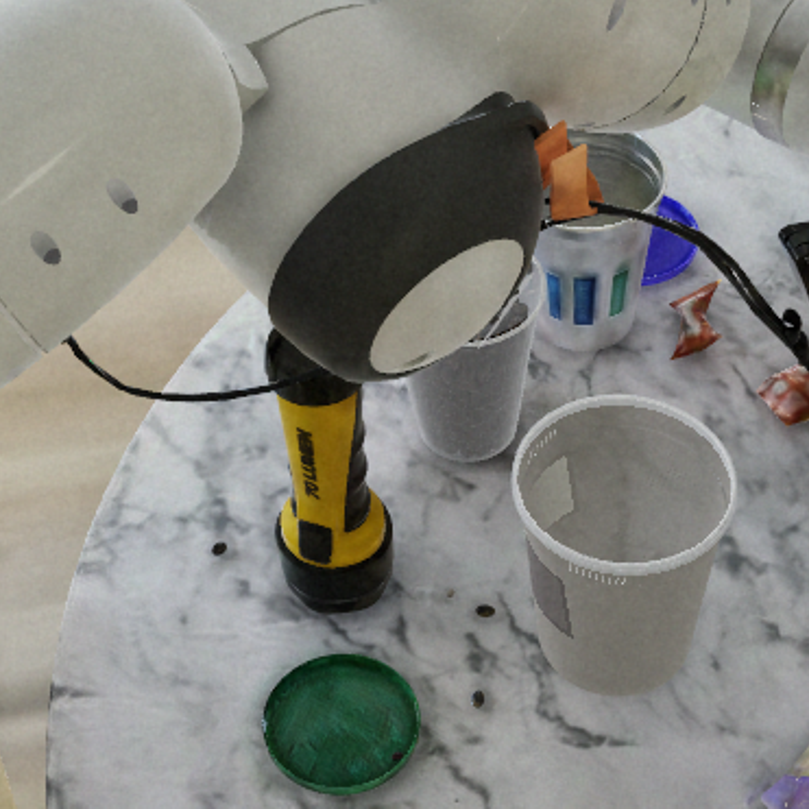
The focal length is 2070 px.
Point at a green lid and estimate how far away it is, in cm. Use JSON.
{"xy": [352, 740], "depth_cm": 112.6}
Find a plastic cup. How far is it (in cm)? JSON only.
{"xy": [605, 607], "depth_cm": 106.6}
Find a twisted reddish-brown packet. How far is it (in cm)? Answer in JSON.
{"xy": [694, 339], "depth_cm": 130.0}
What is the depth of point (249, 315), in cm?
136.2
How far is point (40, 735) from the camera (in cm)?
202.0
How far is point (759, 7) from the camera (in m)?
1.033
